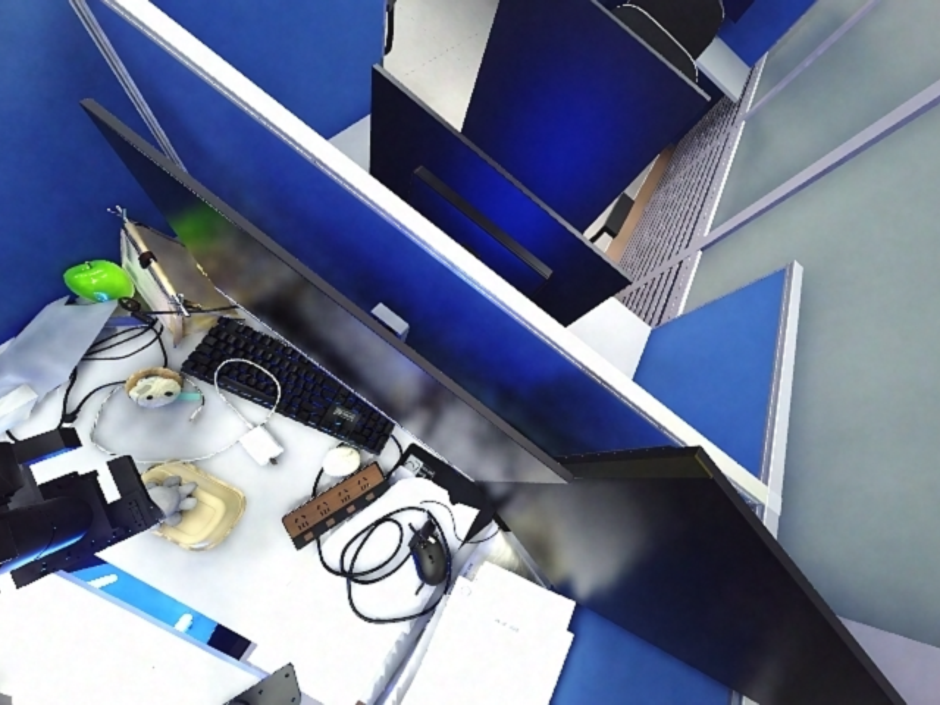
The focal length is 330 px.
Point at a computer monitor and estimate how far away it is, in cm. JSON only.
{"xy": [387, 384], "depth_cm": 46.8}
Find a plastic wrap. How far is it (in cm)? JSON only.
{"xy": [52, 351], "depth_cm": 56.2}
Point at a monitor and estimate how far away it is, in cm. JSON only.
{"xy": [660, 526], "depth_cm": 33.6}
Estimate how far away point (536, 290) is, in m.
0.690
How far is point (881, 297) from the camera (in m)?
0.629
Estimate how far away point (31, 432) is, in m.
0.566
